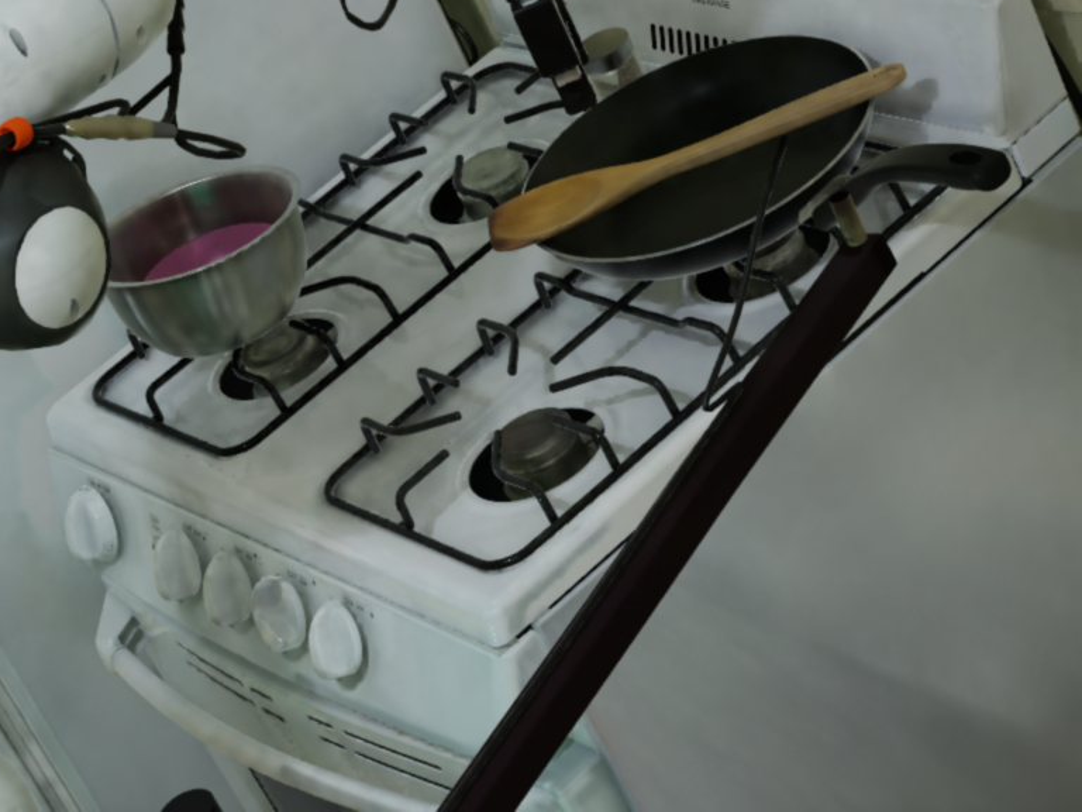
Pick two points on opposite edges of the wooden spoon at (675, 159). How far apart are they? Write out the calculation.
True size ≈ 30.9 cm
Opposite edges: (489, 234), (904, 68)
Size in the image = sqrt((904 - 489)^2 + (234 - 68)^2) = 447 px
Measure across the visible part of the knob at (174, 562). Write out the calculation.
True size ≈ 5.1 cm
Opposite edges: (166, 530), (183, 597)
Size in the image = sqrt((183 - 166)^2 + (597 - 530)^2) = 69 px
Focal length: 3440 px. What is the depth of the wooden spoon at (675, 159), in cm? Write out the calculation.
Distance from the camera = focal length * true size / size in the image = 3440 * 30.9 / 447 = 237.8 cm
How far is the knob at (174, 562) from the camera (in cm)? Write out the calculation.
Distance from the camera = focal length * true size / size in the image = 3440 * 5.1 / 69 = 254.3 cm
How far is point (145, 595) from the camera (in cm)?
263.1
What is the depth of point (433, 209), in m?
2.87
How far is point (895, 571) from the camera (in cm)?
237.7
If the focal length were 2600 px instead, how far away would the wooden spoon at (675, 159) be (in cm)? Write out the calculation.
Distance from the camera = focal length * true size / size in the image = 2600 * 30.9 / 447 = 179.7 cm
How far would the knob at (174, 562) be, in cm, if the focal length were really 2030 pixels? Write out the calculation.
Distance from the camera = focal length * true size / size in the image = 2030 * 5.1 / 69 = 150.0 cm
